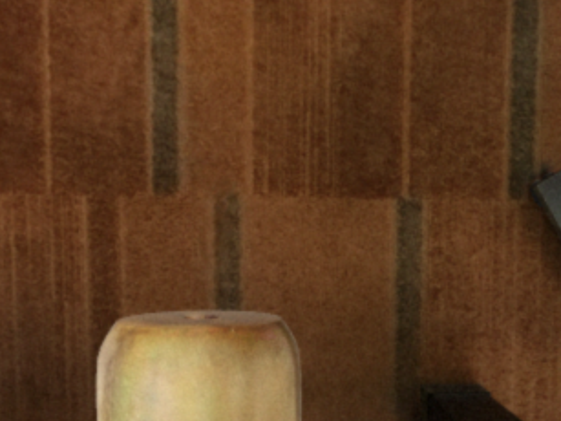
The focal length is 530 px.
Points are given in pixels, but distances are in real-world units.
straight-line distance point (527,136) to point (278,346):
935mm.
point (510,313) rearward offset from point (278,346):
796mm.
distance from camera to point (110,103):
940mm.
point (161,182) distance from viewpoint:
926mm.
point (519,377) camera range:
873mm.
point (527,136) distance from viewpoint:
907mm.
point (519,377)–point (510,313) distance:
115mm.
